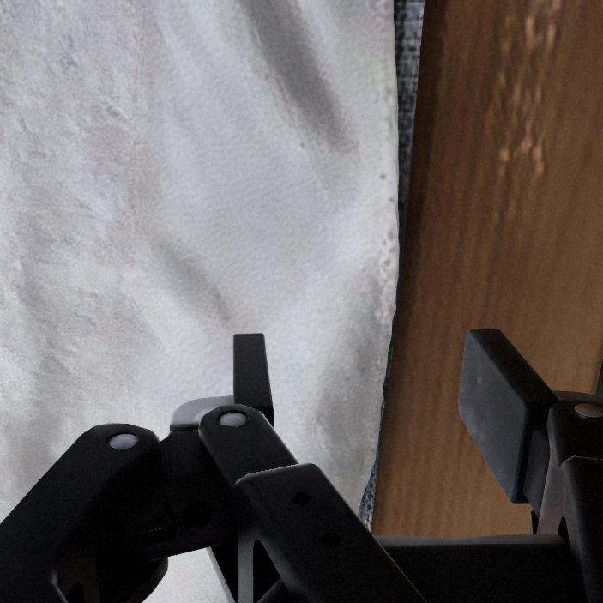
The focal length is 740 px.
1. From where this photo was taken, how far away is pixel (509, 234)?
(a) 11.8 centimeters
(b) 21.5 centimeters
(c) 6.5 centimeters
(b) 21.5 centimeters
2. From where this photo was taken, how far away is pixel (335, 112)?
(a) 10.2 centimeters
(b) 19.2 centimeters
(b) 19.2 centimeters
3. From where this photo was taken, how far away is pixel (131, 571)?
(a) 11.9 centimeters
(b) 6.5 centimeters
(a) 11.9 centimeters
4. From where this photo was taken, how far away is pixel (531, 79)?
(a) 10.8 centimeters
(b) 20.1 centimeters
(b) 20.1 centimeters
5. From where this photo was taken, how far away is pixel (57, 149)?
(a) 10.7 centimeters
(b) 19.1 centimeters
(b) 19.1 centimeters
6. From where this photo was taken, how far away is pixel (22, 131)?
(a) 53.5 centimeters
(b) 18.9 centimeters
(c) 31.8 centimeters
(b) 18.9 centimeters
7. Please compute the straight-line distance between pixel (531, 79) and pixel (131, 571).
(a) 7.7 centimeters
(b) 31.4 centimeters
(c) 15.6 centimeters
(c) 15.6 centimeters
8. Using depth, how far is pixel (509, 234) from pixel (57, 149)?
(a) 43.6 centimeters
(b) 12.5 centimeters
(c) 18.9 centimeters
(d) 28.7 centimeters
(b) 12.5 centimeters
